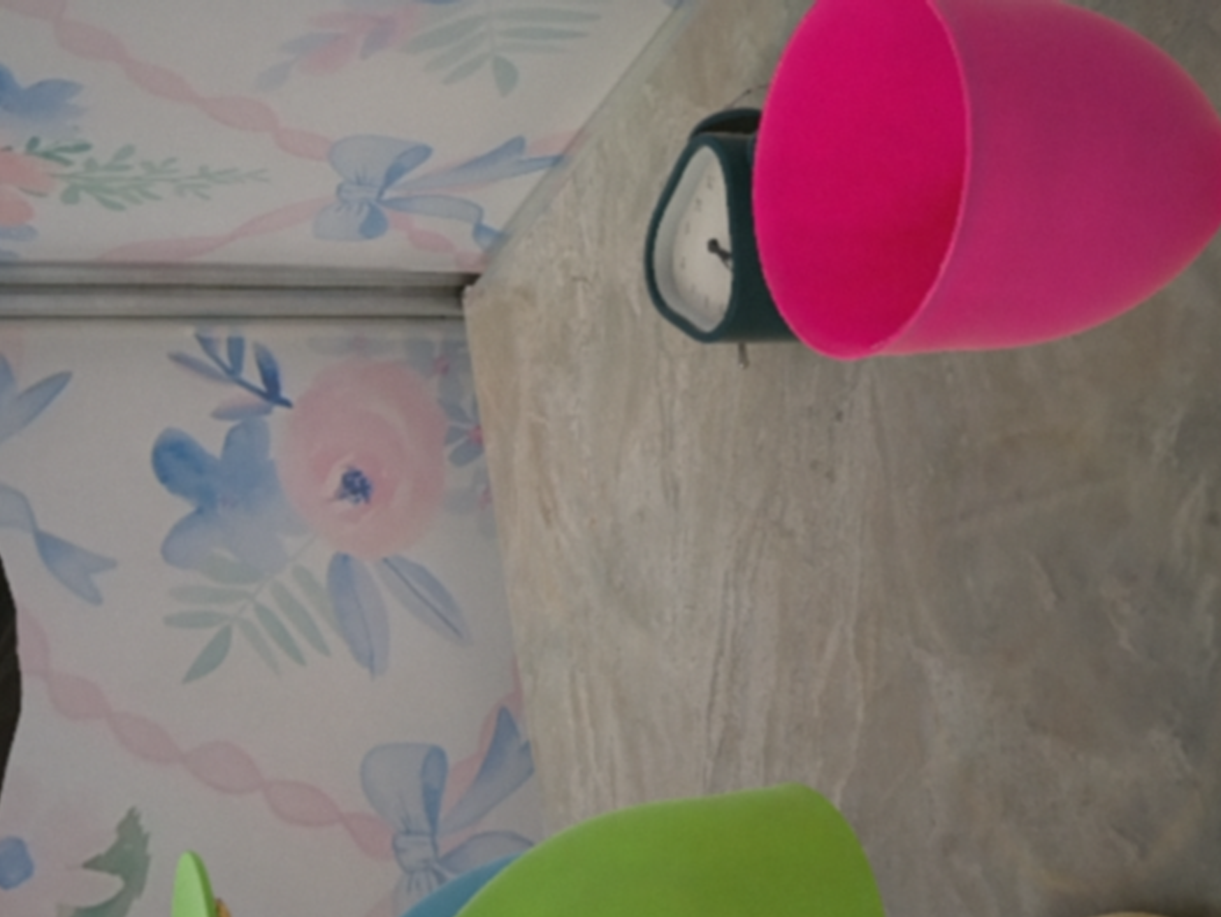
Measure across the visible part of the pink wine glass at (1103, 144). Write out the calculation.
Physical size ≈ 6.6 cm
Edge pixels: (1103, 16), (1103, 322)
Apparent size = 322 − 16 = 306 px
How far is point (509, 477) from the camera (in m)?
0.983
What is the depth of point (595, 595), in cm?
87.1
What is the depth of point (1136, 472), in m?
0.478
